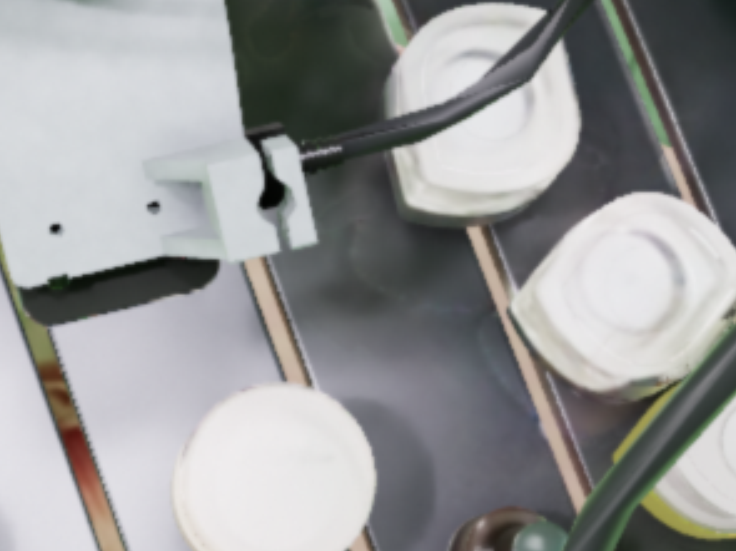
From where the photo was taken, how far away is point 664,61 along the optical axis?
1.766 feet

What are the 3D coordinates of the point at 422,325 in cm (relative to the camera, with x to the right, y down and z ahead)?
(1.6, 1.4, 51.0)

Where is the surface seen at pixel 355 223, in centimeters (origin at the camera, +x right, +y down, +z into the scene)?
(-0.4, -1.5, 51.3)

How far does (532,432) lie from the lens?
0.509 metres

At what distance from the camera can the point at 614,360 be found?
483mm

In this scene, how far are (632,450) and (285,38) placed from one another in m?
0.385

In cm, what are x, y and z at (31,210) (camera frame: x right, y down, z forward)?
(-6.7, -1.3, 35.4)

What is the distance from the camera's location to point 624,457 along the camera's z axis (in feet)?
0.484

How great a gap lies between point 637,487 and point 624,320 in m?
0.342

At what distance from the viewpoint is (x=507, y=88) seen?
0.380 m

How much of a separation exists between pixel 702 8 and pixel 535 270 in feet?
0.322

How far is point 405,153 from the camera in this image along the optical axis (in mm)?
493

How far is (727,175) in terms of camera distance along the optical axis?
0.534m

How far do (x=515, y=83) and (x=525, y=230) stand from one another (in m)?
0.144

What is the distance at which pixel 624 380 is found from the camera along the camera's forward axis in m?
0.482

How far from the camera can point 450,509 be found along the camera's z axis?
19.73 inches
